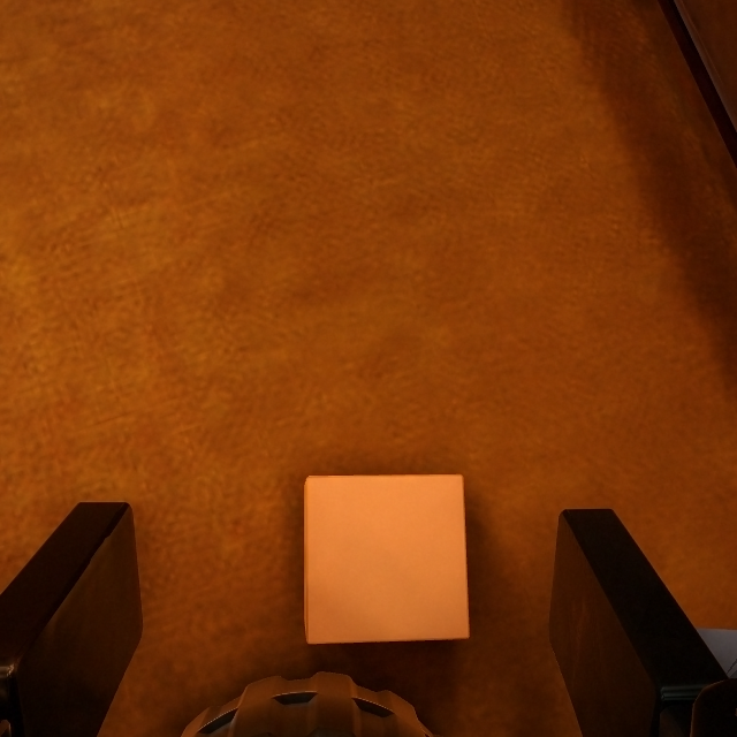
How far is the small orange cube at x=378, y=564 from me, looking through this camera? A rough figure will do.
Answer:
About 5 in.
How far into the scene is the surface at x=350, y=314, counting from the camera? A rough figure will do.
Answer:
The depth is 6 in.
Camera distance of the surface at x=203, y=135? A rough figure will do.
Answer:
About 6 in.
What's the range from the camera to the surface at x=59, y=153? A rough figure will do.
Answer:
Close to 6 in.
